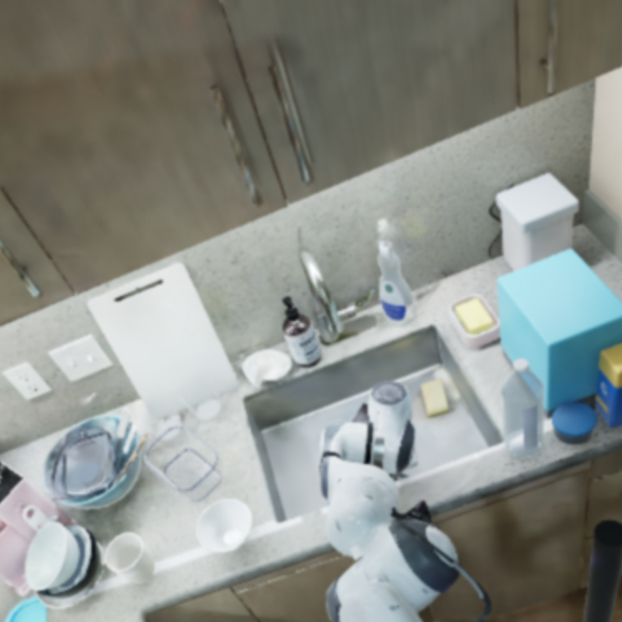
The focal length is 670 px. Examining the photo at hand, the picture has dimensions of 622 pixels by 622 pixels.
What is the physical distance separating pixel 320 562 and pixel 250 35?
3.425ft

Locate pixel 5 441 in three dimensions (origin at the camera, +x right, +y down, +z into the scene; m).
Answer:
(-0.855, 0.367, 1.771)

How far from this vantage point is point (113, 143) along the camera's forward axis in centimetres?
105.1

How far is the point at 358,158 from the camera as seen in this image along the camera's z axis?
1.19 meters

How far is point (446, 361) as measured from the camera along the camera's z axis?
1760 millimetres

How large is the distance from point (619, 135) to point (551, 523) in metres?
0.87

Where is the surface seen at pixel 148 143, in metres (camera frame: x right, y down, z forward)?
(-0.255, -0.250, 1.067)

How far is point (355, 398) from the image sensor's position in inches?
71.69

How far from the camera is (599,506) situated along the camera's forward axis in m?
1.59

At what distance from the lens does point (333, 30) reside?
1052 mm

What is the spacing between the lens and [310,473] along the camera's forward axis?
5.512 feet

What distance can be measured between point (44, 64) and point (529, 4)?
2.345 feet

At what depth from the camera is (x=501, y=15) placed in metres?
1.11
